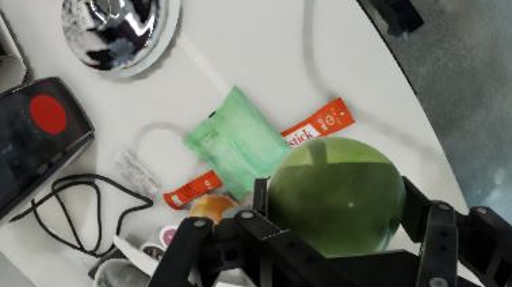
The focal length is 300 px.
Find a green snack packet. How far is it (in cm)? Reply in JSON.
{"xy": [241, 129], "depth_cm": 31.5}
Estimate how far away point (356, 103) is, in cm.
31.4
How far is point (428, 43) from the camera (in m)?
1.05
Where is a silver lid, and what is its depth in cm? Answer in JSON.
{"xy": [130, 0], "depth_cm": 23.5}
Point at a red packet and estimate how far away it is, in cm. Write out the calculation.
Location: (318, 122)
Edges: (288, 142), (347, 109)
Span in the image = √((347 − 288)² + (142 − 109)²) = 68 px
Actual span ≈ 7.3 cm
Distance from the camera = focal length × actual span / span in the image = 300 × 7.3 / 68 = 32.2 cm
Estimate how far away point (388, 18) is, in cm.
101.7
